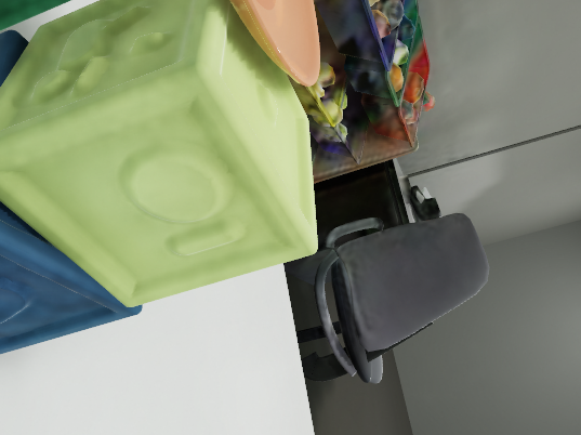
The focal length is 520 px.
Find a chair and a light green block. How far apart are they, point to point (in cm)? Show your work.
Chair: pixel (371, 311), depth ≈ 166.5 cm
Light green block: pixel (174, 105), depth ≈ 9.1 cm
Gap across the image ≈ 32.5 cm
Depth gap = 166.5 − 9.1 = 157.4 cm
Total distance = √(gap across the image² + depth gap²) = √(32.5² + 157.4²) = 160.7 cm
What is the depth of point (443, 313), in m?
1.625
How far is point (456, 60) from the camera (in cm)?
187.9
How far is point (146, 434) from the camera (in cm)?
20.6
